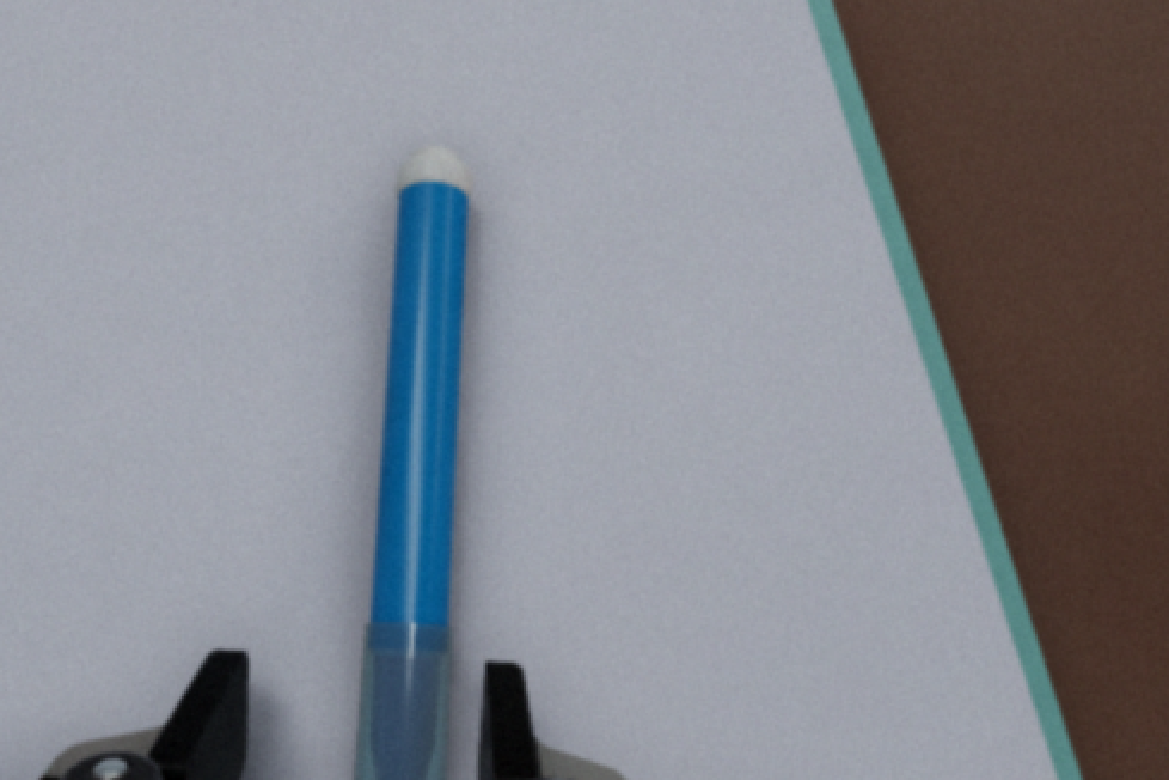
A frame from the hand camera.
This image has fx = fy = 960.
### Depth to the blue marker @ (407, 568), please. Tell me briefly.
6.6 in, roughly.

### The blue marker @ (407, 568): how wide? Tell me briefly.
Looks like 0.5 in.

### Estimate the physical length of the blue marker @ (407, 568) from the picture. Tell me briefly.
Looks like 3.6 in.

